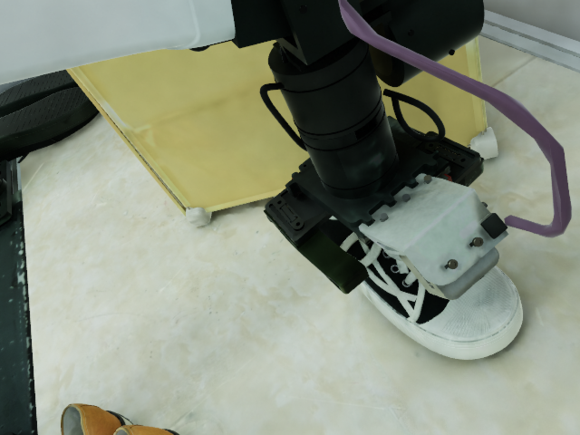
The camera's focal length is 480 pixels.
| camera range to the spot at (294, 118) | 295mm. |
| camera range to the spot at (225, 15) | 213mm. |
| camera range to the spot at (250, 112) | 483mm. |
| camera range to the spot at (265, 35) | 226mm. |
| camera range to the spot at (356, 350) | 425mm. |
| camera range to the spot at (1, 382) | 569mm. |
